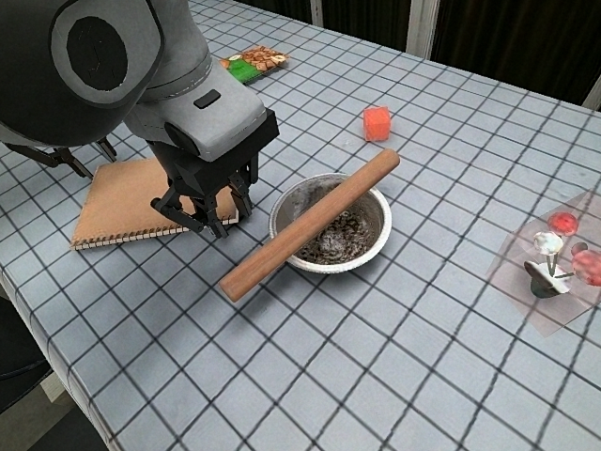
Camera distance of the spot at pixel x=285, y=209? Answer: 414 millimeters
What's the depth of the snack bag located at x=251, y=64 in this frame? Answer: 644 millimeters
How far off is the bowl located at x=380, y=227 from the orange block located at x=380, y=130? Answer: 190 millimeters
What's the distance to the wooden stick located at x=324, y=213 from the camera position? Answer: 356 millimeters
In this picture, how far from the camera is the orange block located at x=380, y=130? Answer: 499 millimeters
Estimate the distance between the camera and the spot at pixel x=49, y=426. Answer: 1026 millimeters
